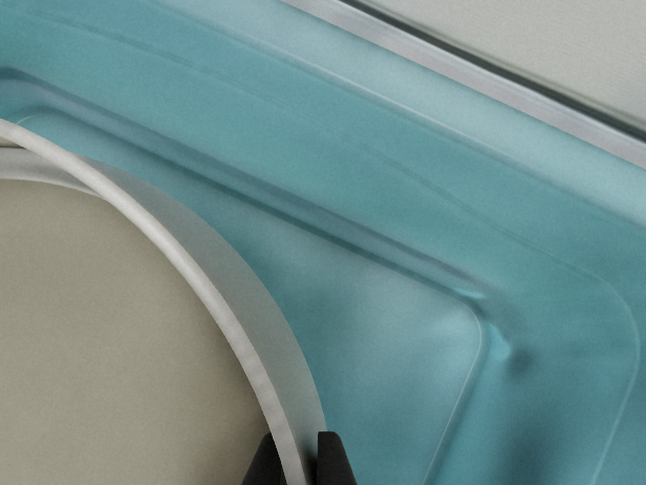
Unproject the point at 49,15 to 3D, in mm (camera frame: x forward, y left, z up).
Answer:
(198, 85, 70)

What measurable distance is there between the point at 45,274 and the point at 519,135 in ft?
0.373

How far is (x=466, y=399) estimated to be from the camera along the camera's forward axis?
315 millimetres

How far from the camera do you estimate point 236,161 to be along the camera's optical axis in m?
0.264

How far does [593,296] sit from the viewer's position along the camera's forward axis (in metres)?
0.218

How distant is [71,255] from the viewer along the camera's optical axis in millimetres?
133

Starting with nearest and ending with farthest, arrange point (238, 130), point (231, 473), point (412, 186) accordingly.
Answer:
point (231, 473) → point (412, 186) → point (238, 130)

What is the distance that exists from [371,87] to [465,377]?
201 millimetres

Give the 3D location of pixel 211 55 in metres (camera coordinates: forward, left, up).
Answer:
(0.174, 0.030, 0.051)

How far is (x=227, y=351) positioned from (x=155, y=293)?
0.062ft

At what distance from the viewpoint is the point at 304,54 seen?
157mm

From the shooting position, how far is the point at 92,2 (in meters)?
0.175

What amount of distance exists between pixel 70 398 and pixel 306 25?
102 millimetres

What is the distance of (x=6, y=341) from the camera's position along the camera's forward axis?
13.6cm

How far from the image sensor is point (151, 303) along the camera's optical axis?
13.0 centimetres

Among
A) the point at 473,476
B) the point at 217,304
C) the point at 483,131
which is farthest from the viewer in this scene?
the point at 473,476

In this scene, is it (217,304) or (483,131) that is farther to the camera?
(483,131)

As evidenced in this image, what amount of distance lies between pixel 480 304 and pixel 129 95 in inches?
7.39

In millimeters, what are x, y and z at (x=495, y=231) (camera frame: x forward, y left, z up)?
(207, -56, 4)

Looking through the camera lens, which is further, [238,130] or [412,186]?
[238,130]

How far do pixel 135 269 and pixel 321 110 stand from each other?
0.241 feet

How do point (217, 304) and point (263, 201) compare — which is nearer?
point (217, 304)

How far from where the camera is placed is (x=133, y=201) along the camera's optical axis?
0.090 m
